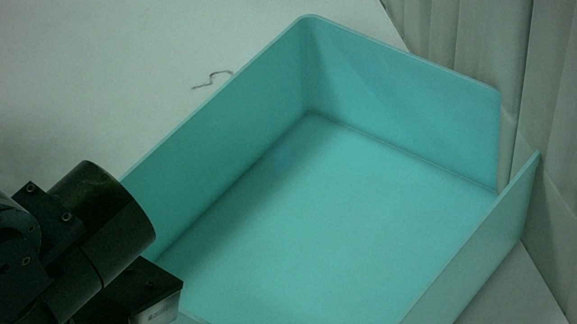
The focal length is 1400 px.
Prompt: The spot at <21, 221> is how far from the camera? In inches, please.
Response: 27.3 inches.

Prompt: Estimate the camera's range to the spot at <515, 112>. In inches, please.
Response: 42.5 inches.

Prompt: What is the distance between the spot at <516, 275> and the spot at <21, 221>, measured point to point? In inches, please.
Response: 19.9 inches.

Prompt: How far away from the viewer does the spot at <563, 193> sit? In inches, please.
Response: 39.9 inches.

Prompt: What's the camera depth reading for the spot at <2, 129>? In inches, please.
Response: 48.4 inches.

